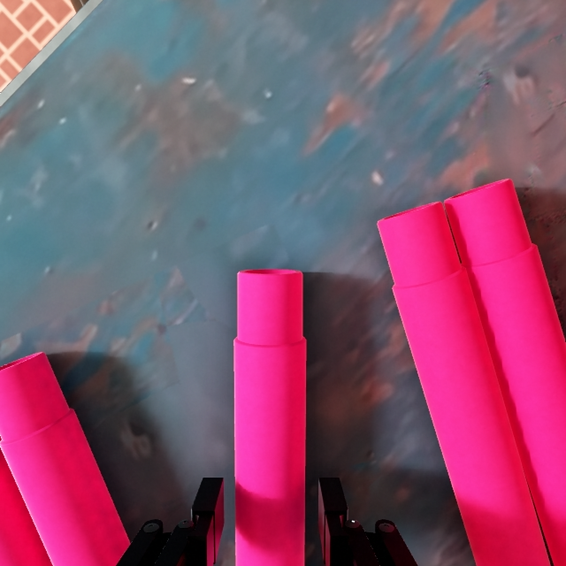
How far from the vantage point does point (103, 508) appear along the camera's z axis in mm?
176

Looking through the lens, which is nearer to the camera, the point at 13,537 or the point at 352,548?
the point at 352,548

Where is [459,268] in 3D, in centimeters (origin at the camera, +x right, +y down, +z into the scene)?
(5.9, -0.5, 16.3)

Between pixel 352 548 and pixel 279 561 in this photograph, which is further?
pixel 279 561

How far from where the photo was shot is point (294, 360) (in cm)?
16.3

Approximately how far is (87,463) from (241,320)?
78 millimetres

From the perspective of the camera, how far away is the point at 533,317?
0.159m

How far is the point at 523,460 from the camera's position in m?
0.177

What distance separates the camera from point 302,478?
17.2cm

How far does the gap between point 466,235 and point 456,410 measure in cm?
5.9

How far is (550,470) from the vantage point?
168 mm

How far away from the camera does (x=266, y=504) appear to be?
0.166 m

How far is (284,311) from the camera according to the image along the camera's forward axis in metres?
0.161

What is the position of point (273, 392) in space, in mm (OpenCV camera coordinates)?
(-3, 36, 162)

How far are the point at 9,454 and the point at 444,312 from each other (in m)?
0.154

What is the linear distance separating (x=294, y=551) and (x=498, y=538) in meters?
0.071
